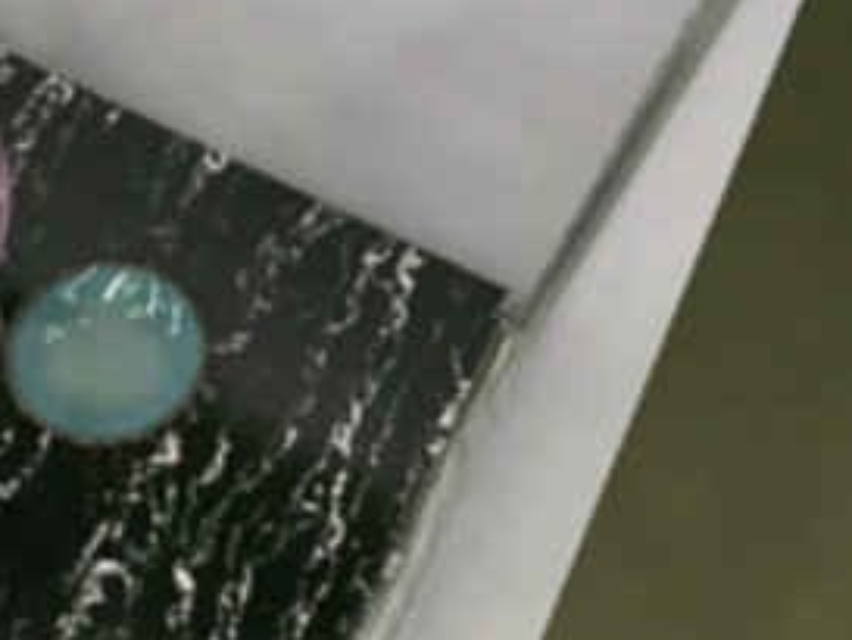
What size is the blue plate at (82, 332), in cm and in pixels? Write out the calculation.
Real span: about 21.5 cm
Edges: (3, 354), (205, 354)
Apparent span = 205 - 3 = 202 px
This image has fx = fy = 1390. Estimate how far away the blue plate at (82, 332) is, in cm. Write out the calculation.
Depth = focal length * real span / apparent span = 1390 * 21.5 / 202 = 147.9 cm
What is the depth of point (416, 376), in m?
1.573
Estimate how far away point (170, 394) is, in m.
1.486
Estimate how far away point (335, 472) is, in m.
1.515
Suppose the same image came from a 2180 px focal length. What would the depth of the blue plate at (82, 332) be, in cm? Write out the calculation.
Depth = focal length * real span / apparent span = 2180 * 21.5 / 202 = 232.0 cm
